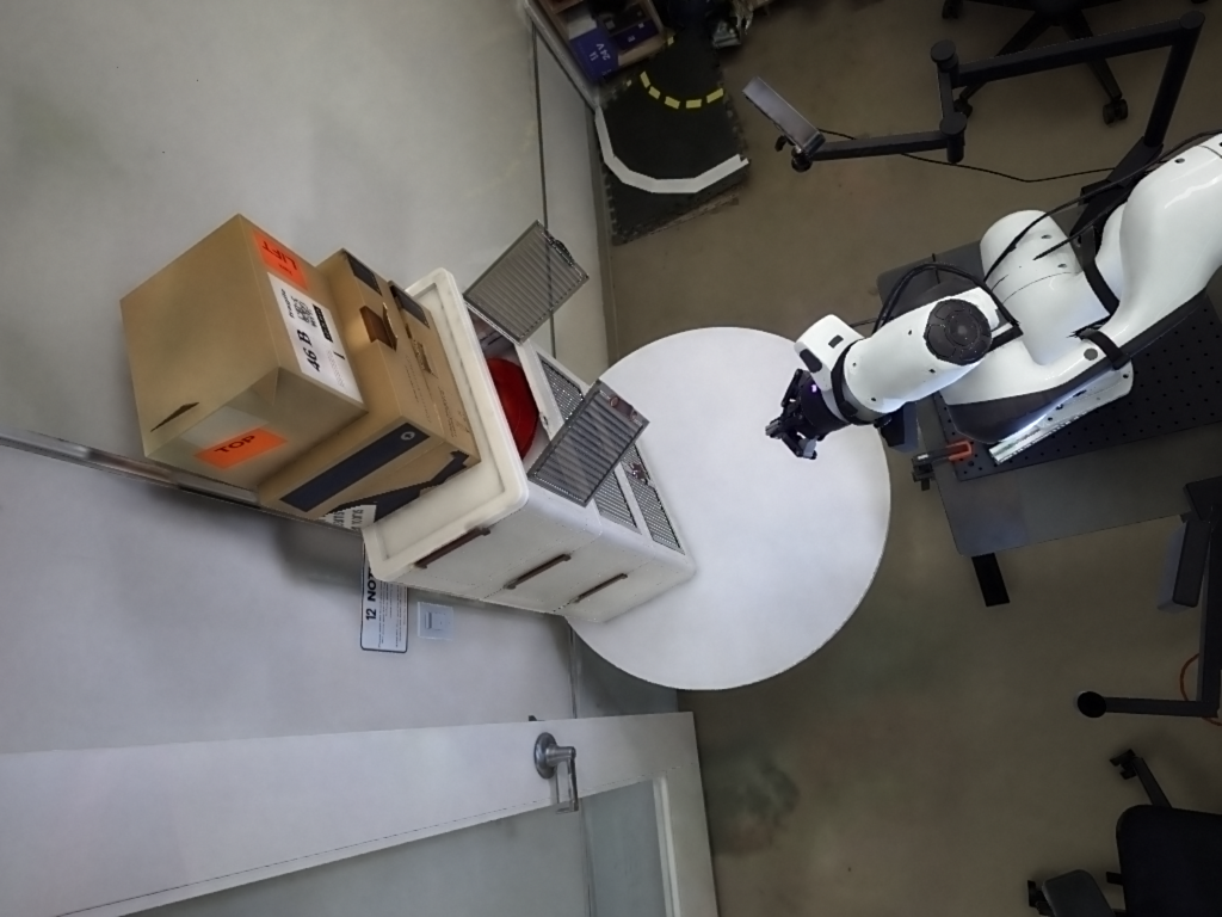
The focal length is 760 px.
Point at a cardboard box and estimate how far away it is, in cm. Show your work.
Position in the image: (230, 340)
Edge pixels: (169, 263), (295, 459)
Apparent size = sqrt((295 - 169)**2 + (459 - 263)**2) = 233 px
True size ~ 30.2 cm
Depth = focal length * true size / apparent size = 760 * 30.2 / 233 = 98.5 cm
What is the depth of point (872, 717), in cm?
225.4
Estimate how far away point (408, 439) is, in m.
1.060
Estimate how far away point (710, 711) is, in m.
2.459
